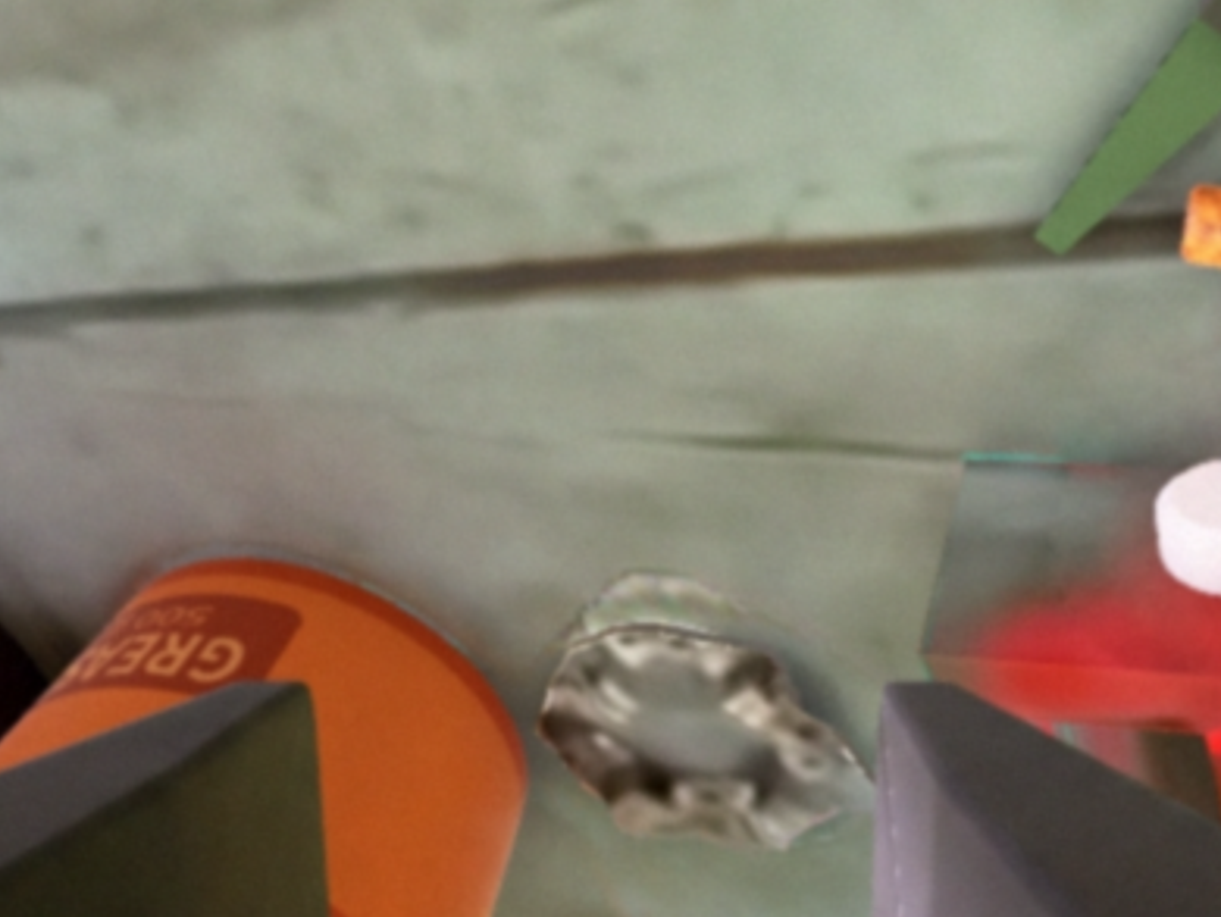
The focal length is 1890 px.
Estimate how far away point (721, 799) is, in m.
0.376
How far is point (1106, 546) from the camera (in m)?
0.291
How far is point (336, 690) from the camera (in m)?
0.351
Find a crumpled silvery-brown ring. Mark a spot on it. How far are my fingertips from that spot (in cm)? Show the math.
Where the fingertips would meet: pixel (599, 839), depth ~ 7.2 cm
Crumpled silvery-brown ring: pixel (655, 762), depth ~ 37.3 cm
Ahead = object depth - fingertip depth = 37.3 - 7.2 = 30.1 cm
Right of the fingertips ~ -0.6 cm
Down from the fingertips ~ 7.5 cm
Distance = sqrt(ahead**2 + right**2 + down**2) = sqrt(30.1**2 + (-0.6)**2 + 7.5**2) = 31.0 cm
